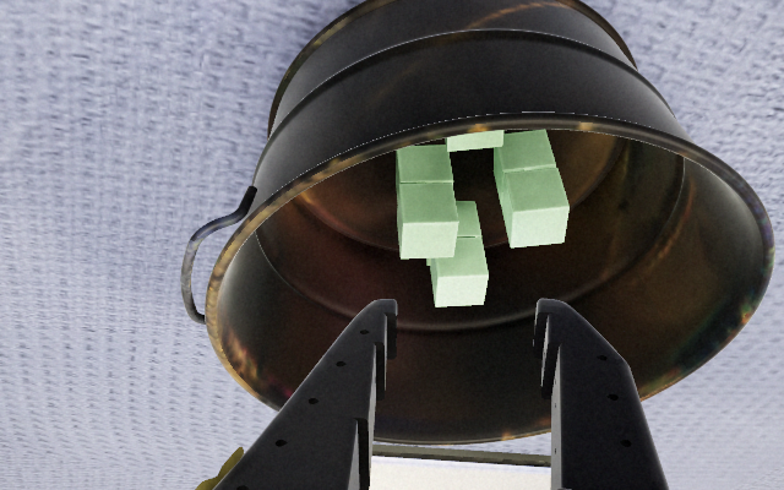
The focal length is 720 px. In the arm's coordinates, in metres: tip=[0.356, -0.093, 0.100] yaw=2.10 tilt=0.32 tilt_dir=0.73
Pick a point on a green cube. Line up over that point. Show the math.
Green cube: pixel (510, 157)
Spot straight below the gripper: (414, 21)
Gap right in the picture ≈ 0.037 m
Gap up in the picture ≈ -0.063 m
Picture right, in the arm's axes = (cos(yaw), sin(yaw)) = (cos(2.10), sin(2.10)) = (-0.505, 0.863)
Picture up, in the arm's axes = (-sin(yaw), cos(yaw)) = (-0.863, -0.505)
Move = gap right × picture right + gap up × picture up = 0.037 × (-0.505, 0.863) + (-0.063) × (-0.863, -0.505) = (0.036, 0.064) m
Goal = tip + move = (0.356, -0.093) + (0.036, 0.064) = (0.392, -0.029) m
Distance to move = √(0.036² + 0.064²) = 0.073 m
Lined up to begin with (within 0.02 m)? 0.073 ≥ 0.02, so no
